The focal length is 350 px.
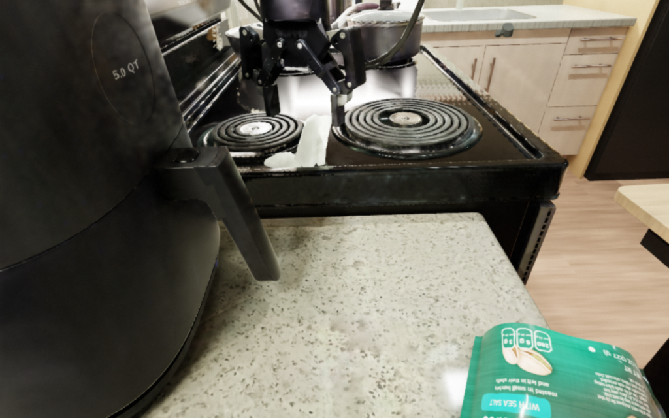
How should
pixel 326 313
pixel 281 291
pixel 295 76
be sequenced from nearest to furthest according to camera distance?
pixel 326 313
pixel 281 291
pixel 295 76

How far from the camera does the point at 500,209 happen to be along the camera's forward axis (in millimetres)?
459

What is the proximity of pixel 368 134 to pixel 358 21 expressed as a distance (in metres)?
0.46

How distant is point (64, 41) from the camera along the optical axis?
173 mm

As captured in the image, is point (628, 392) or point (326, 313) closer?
point (628, 392)

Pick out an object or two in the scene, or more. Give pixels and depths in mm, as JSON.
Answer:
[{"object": "drawer", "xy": [583, 40], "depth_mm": 1764}, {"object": "white scrap", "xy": [317, 140], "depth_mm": 468}]

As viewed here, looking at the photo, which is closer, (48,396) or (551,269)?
(48,396)

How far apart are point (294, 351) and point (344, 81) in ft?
0.89

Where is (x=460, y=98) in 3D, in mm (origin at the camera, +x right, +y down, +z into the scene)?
(237, -209, 667)

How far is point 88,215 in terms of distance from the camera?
7.52 inches

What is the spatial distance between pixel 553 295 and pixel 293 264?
1.43 m

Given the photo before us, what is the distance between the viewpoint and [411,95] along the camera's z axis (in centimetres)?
69.2

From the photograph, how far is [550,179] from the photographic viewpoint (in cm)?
43.4

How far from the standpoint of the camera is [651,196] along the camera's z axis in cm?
54.5

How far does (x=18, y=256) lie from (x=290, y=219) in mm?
301

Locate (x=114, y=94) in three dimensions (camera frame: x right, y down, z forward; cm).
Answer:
(-13.0, -6.8, 20.9)

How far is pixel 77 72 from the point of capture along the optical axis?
0.18 meters

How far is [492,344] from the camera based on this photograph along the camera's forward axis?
0.26 meters
